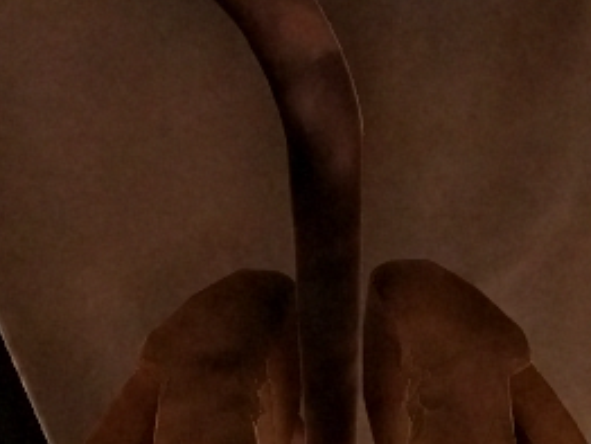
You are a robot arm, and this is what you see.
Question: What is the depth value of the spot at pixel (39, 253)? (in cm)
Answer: 12.0 centimeters

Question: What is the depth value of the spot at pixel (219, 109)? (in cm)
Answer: 11.9 centimeters

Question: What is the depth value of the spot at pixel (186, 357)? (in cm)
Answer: 10.0 centimeters

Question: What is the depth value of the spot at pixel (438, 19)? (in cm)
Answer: 13.0 centimeters

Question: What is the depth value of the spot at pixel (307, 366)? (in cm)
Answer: 11.3 centimeters

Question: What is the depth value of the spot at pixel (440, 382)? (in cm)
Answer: 9.3 centimeters

